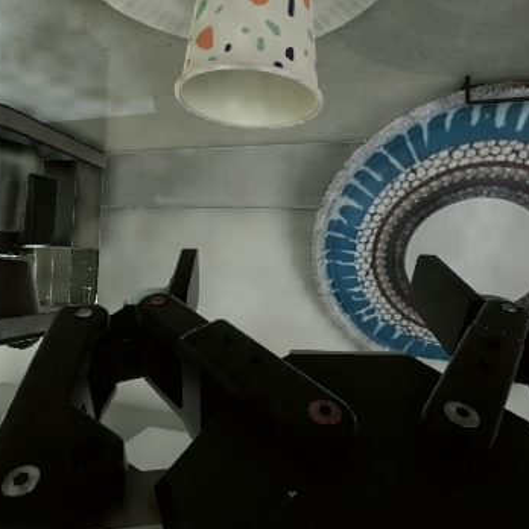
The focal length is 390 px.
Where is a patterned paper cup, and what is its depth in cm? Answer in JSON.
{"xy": [272, 28], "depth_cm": 20.0}
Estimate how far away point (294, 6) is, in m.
0.208
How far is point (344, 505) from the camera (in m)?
0.061
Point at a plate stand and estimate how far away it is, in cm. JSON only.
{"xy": [465, 82], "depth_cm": 41.2}
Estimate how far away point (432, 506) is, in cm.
3.9
